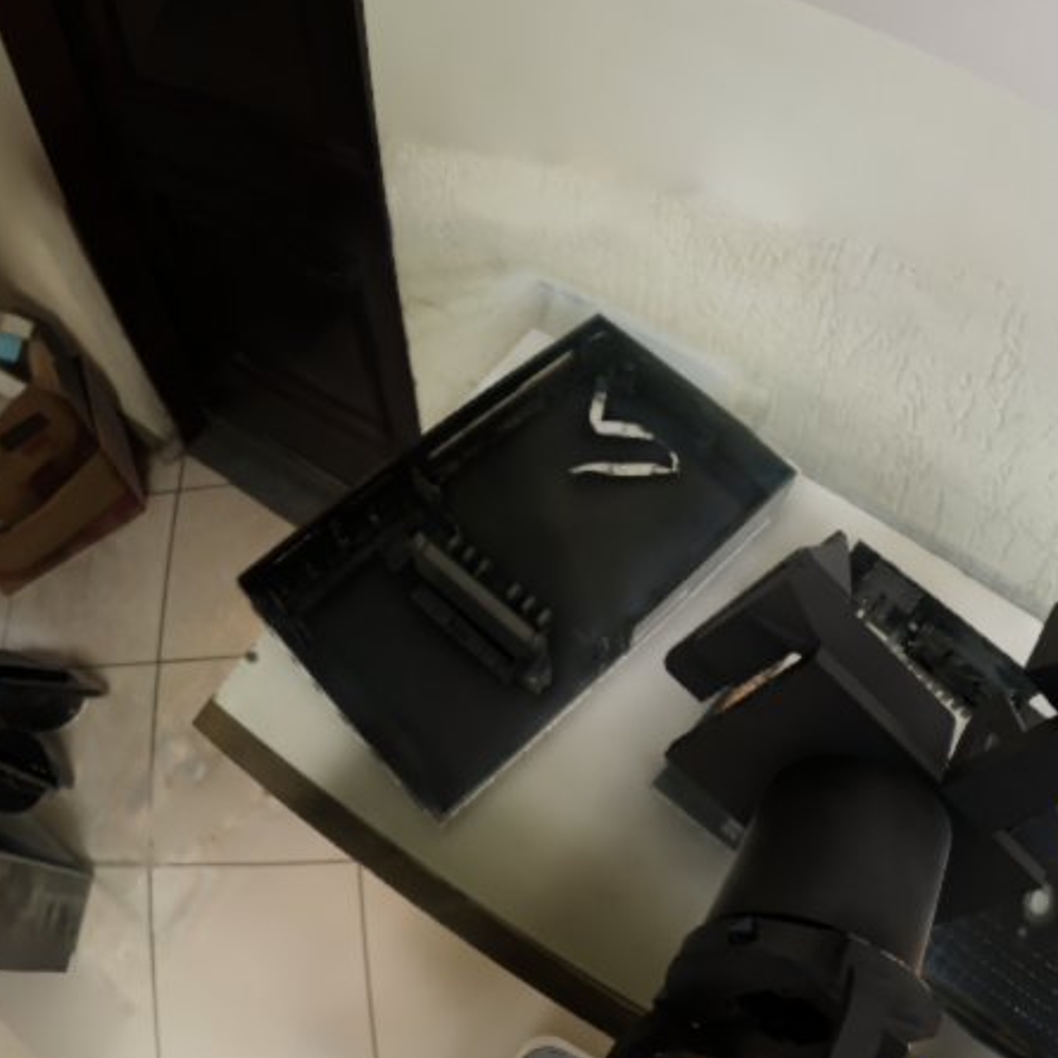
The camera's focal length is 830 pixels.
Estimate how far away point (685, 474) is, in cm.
56.0
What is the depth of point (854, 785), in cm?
19.9
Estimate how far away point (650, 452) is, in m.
0.567
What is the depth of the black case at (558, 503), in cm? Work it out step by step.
Physical size ≈ 31.6 cm
Endpoints: (332, 707), (693, 383)
Apparent size = √((693 - 332)² + (707 - 383)²) = 485 px
Distance from the camera = focal length · physical size / apparent size = 830 · 31.6 / 485 = 54.1 cm
